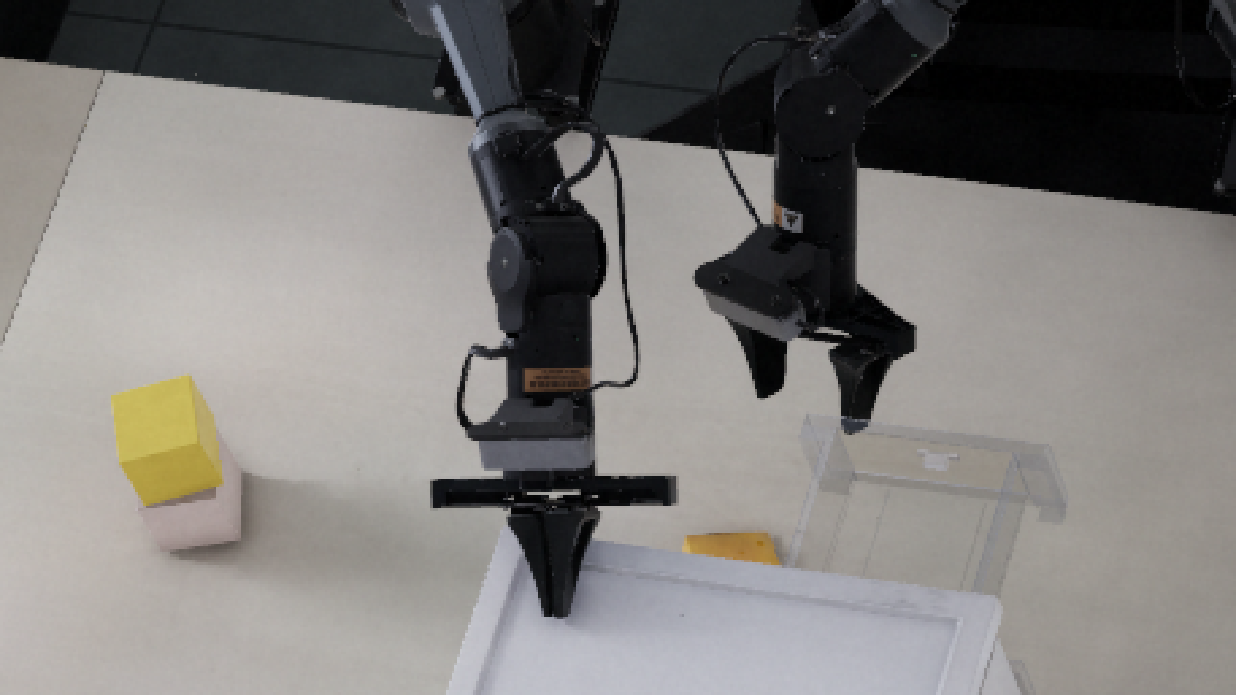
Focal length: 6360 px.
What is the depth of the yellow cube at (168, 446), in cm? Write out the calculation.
Actual size ≈ 8.1 cm
Edge pixels: (151, 384), (181, 494)
Apparent size = √((181 - 151)² + (494 - 384)²) = 114 px
Distance = focal length · actual size / apparent size = 6360 · 8.1 / 114 = 451.9 cm
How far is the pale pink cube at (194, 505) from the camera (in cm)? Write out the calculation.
Actual size ≈ 8.0 cm
Edge pixels: (150, 532), (240, 478)
Apparent size = √((240 - 150)² + (532 - 478)²) = 105 px
Distance = focal length · actual size / apparent size = 6360 · 8.0 / 105 = 484.6 cm
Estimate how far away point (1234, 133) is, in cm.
446.7
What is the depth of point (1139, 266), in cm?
447.6
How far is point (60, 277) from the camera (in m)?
4.735
